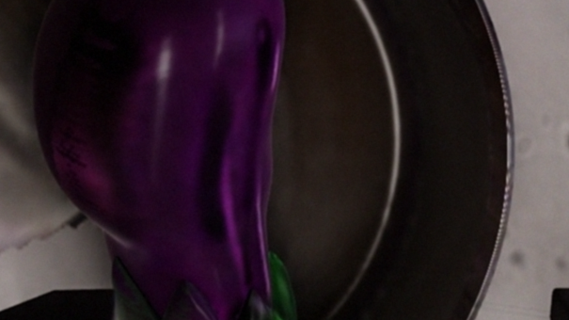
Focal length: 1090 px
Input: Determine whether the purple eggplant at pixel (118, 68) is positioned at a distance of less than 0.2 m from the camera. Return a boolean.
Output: true
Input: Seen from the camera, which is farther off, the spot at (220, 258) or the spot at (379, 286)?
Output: The spot at (379, 286) lies farther out.
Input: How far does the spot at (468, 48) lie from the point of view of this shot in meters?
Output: It's about 0.146 m away.
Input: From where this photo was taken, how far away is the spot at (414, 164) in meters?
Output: Close to 0.169 m.
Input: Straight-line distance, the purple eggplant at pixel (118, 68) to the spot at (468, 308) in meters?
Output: The distance is about 0.058 m.
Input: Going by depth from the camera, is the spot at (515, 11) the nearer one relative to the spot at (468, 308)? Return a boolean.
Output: false
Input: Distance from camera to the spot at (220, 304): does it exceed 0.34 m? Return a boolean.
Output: false
